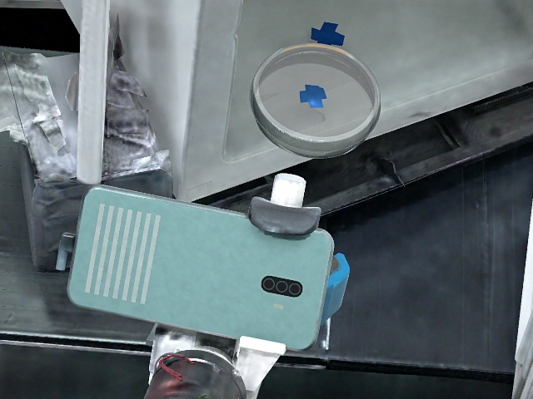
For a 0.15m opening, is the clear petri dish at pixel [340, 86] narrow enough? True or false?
True.
